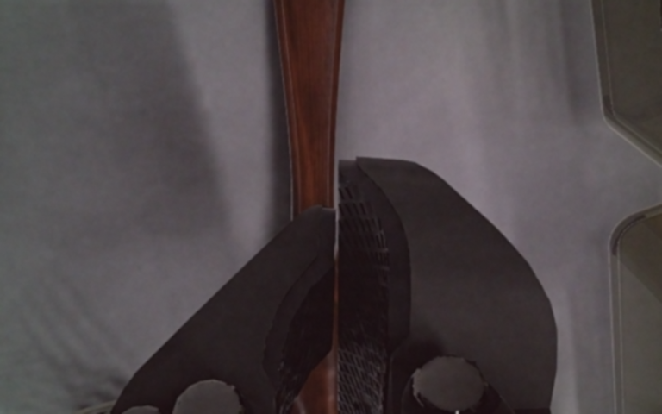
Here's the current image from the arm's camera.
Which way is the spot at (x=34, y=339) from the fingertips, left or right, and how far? left 78 millimeters
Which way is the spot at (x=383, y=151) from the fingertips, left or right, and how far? right 10 millimeters
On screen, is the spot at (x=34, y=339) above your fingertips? no
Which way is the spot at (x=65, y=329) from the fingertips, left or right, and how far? left 71 millimeters
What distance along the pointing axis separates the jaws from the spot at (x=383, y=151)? approximately 49 millimeters
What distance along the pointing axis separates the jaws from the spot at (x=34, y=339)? approximately 16 millimeters
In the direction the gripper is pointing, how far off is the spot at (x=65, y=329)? approximately 18 millimeters
